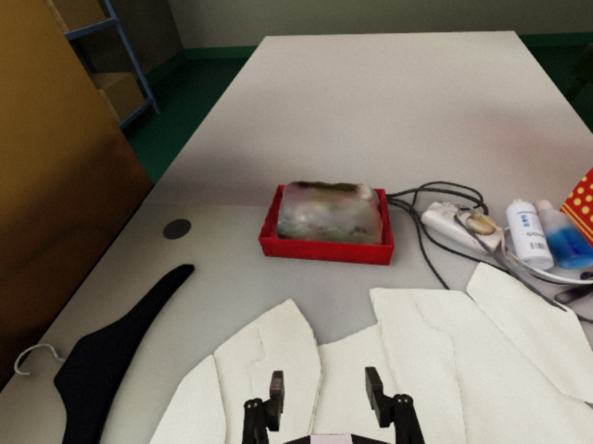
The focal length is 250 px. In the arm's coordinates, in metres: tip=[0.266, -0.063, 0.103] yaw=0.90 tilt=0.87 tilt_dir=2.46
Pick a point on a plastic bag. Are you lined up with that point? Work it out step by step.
Plastic bag: pixel (298, 217)
Where the gripper would land, going straight down: (320, 409)
Offset right in the image ≈ -0.018 m
Offset up in the image ≈ 0.240 m
Image right, in the arm's axes = (cos(yaw), sin(yaw)) = (cos(0.90), sin(0.90)) = (0.622, 0.783)
Image up, in the arm's axes = (-sin(yaw), cos(yaw)) = (-0.783, 0.622)
Move = offset right * image right + offset up * image up = -0.018 * (0.622, 0.783) + 0.240 * (-0.783, 0.622) = (-0.199, 0.135) m
Goal = tip + move = (0.266, -0.063) + (-0.199, 0.135) = (0.067, 0.072) m
Distance to move = sqrt((-0.199)^2 + 0.135^2) = 0.240 m
Lined up (within 0.02 m)? 0.240 >= 0.02, so no
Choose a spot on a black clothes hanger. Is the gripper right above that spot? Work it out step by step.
Black clothes hanger: pixel (86, 386)
Where the gripper would land, going straight down: (320, 409)
Offset right in the image ≈ -0.280 m
Offset up in the image ≈ 0.027 m
Image right, in the arm's axes = (cos(yaw), sin(yaw)) = (cos(0.90), sin(0.90)) = (0.622, 0.783)
Image up, in the arm's axes = (-sin(yaw), cos(yaw)) = (-0.783, 0.622)
Move = offset right * image right + offset up * image up = -0.280 * (0.622, 0.783) + 0.027 * (-0.783, 0.622) = (-0.195, -0.202) m
Goal = tip + move = (0.266, -0.063) + (-0.195, -0.202) = (0.071, -0.265) m
Distance to move = sqrt((-0.195)^2 + (-0.202)^2) = 0.281 m
Lined up (within 0.02 m)? 0.281 >= 0.02, so no
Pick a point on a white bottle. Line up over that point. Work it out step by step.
White bottle: pixel (526, 246)
Where the gripper would land, going straight down: (320, 409)
Offset right in the image ≈ 0.328 m
Offset up in the image ≈ 0.190 m
Image right, in the arm's axes = (cos(yaw), sin(yaw)) = (cos(0.90), sin(0.90)) = (0.622, 0.783)
Image up, in the arm's axes = (-sin(yaw), cos(yaw)) = (-0.783, 0.622)
Move = offset right * image right + offset up * image up = 0.328 * (0.622, 0.783) + 0.190 * (-0.783, 0.622) = (0.055, 0.375) m
Goal = tip + move = (0.266, -0.063) + (0.055, 0.375) = (0.321, 0.312) m
Distance to move = sqrt(0.055^2 + 0.375^2) = 0.379 m
Lined up before moving (within 0.02 m)? 0.379 >= 0.02, so no
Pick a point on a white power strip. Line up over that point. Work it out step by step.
White power strip: pixel (429, 216)
Where the gripper would land, going straight down: (320, 409)
Offset right in the image ≈ 0.215 m
Offset up in the image ≈ 0.271 m
Image right, in the arm's axes = (cos(yaw), sin(yaw)) = (cos(0.90), sin(0.90)) = (0.622, 0.783)
Image up, in the arm's axes = (-sin(yaw), cos(yaw)) = (-0.783, 0.622)
Move = offset right * image right + offset up * image up = 0.215 * (0.622, 0.783) + 0.271 * (-0.783, 0.622) = (-0.078, 0.337) m
Goal = tip + move = (0.266, -0.063) + (-0.078, 0.337) = (0.188, 0.274) m
Distance to move = sqrt((-0.078)^2 + 0.337^2) = 0.346 m
Lined up before moving (within 0.02 m)? 0.346 >= 0.02, so no
